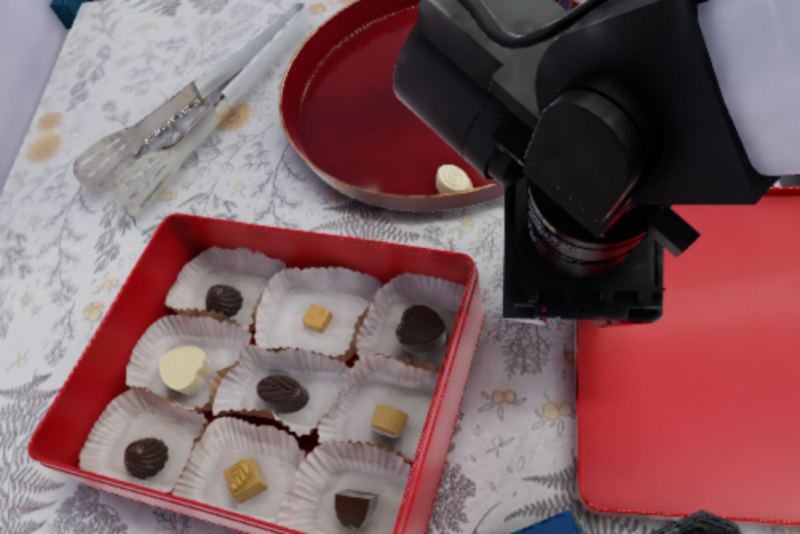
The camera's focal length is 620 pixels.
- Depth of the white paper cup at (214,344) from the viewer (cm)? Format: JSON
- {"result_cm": 47.9}
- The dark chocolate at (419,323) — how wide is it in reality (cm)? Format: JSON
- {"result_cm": 3.5}
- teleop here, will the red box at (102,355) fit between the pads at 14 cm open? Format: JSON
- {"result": false}
